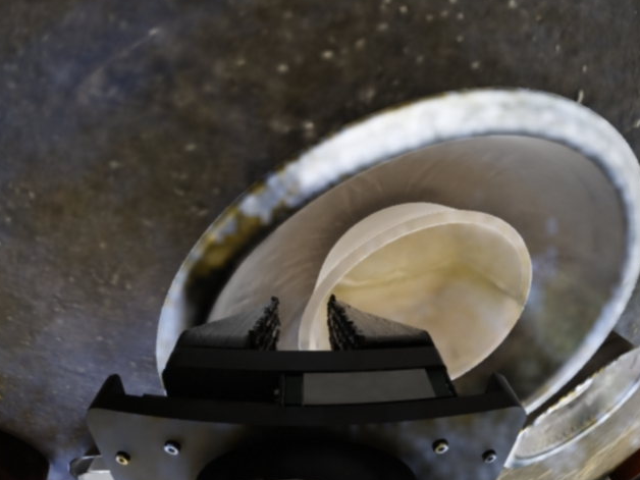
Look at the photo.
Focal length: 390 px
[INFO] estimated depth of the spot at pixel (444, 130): 9.2 cm
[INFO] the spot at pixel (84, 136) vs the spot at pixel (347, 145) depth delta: 5.3 cm
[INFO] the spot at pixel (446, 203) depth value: 18.9 cm
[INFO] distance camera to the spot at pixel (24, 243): 16.4 cm
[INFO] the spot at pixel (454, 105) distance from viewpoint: 8.8 cm
